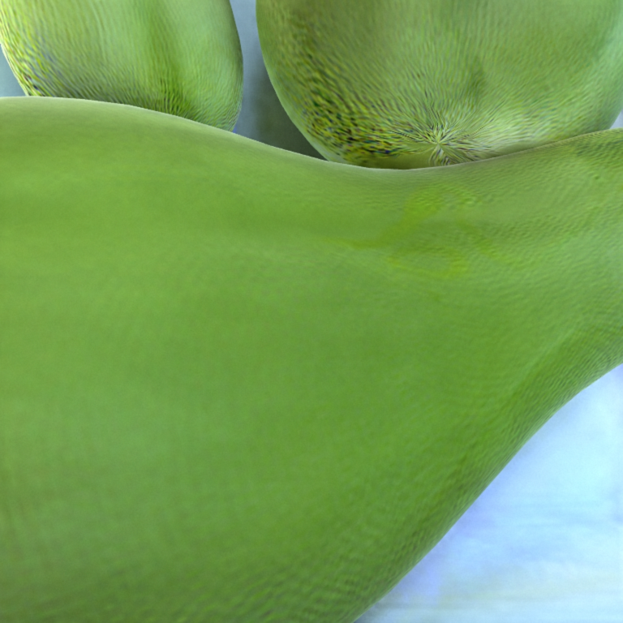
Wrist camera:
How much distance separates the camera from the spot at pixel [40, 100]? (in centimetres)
Around 6.5 cm.
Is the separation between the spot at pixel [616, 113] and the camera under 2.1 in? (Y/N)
N.
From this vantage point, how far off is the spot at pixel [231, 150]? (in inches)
Around 2.6 in.
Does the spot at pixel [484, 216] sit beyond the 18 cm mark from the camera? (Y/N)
N.
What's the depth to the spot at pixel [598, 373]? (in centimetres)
Around 7.6 cm.
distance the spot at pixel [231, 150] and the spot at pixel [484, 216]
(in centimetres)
Around 2.9 cm.
